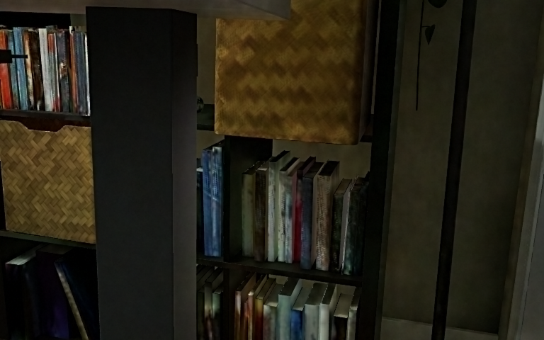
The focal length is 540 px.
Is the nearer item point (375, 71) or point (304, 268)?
point (304, 268)

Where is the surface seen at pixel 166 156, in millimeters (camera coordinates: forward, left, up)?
(633, 124, 16)

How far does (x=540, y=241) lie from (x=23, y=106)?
136.6 centimetres

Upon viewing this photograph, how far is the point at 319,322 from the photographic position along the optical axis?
1380 millimetres

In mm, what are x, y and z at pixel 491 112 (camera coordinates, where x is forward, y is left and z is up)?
(1503, -614, 162)

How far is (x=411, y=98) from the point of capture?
1.55m

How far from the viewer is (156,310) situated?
684mm

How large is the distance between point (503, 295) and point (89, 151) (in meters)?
1.26

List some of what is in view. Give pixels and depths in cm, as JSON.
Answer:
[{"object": "book", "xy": [201, 291], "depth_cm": 147.6}]

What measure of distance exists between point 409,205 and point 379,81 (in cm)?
57.3

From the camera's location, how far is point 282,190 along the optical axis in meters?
1.34

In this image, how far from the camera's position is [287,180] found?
1327 millimetres

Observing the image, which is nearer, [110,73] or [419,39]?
[110,73]

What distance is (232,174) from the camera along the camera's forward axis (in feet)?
4.37

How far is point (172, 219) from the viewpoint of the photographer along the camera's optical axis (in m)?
0.65

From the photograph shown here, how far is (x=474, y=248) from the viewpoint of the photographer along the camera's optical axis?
1598 mm

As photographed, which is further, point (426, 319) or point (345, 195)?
point (426, 319)

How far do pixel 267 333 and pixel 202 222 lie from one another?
339 millimetres
